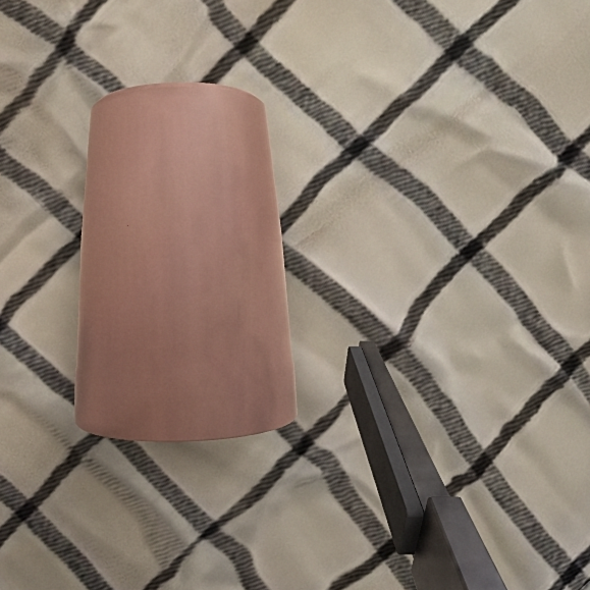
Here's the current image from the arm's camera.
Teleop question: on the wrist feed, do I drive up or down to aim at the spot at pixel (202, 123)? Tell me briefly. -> I'd say up.
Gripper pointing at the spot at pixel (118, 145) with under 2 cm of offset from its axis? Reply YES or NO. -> NO
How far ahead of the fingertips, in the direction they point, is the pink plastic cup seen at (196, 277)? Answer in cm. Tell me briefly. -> Around 3.1 cm to go.
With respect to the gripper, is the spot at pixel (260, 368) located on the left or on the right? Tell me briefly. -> Right, no doubt.
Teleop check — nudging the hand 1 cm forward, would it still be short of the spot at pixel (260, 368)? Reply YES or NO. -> YES
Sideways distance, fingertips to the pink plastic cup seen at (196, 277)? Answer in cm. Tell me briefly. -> Should be 0.8 cm to the right.
